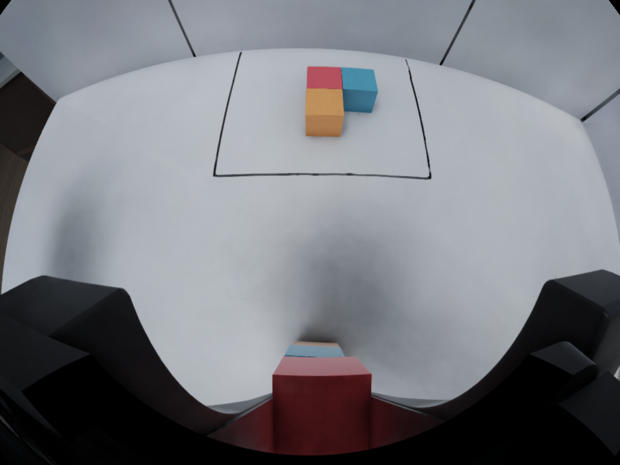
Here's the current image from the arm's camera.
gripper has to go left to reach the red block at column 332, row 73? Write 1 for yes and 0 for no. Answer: 0
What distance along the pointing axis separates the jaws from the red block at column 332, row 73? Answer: 8.3 in in the pointing direction.
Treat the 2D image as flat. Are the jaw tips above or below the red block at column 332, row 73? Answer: In the 2D image, the jaw tips are below the red block at column 332, row 73.
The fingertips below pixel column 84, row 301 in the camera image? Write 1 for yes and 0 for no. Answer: 1.
